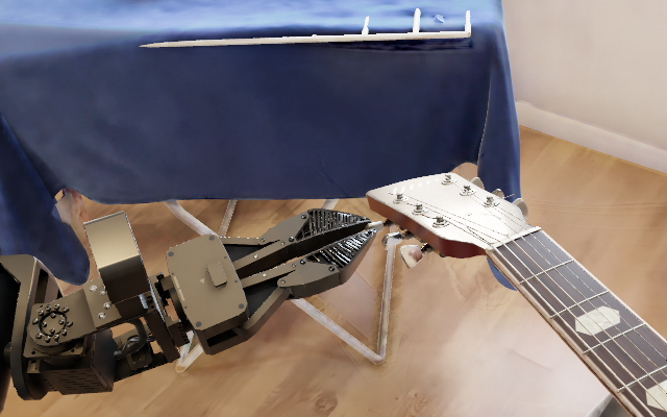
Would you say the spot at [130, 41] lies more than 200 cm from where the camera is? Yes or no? No
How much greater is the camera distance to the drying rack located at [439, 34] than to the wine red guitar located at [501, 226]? 37.8 cm farther.
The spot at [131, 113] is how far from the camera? Looks like 103.9 cm.
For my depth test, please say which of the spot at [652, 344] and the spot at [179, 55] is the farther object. Farther: the spot at [179, 55]
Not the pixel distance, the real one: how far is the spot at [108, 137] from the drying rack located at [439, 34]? Estimated: 52.3 cm.
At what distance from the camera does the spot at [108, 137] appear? Its depth is about 107.3 cm.
